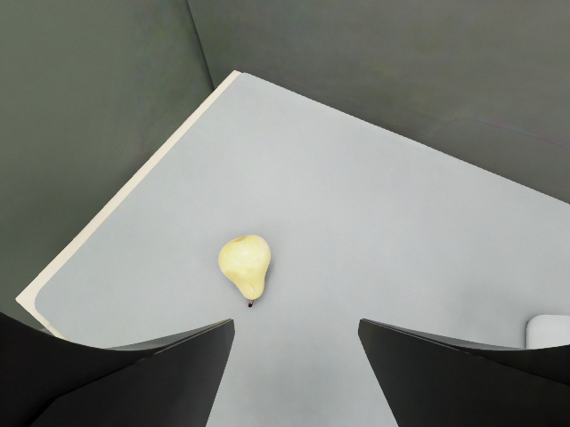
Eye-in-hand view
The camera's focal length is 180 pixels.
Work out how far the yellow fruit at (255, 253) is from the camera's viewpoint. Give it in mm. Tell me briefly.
The distance from the camera to the yellow fruit at (255, 253) is 238 millimeters.

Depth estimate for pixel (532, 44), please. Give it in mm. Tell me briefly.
The z-distance from the camera to pixel (532, 44) is 312 millimeters.

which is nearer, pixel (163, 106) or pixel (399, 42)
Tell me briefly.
Between pixel (163, 106) and pixel (399, 42), the one closer to the camera is pixel (399, 42).

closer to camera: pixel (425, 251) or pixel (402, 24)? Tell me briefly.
Of pixel (402, 24) and pixel (425, 251), the one nearer the lens is pixel (425, 251).

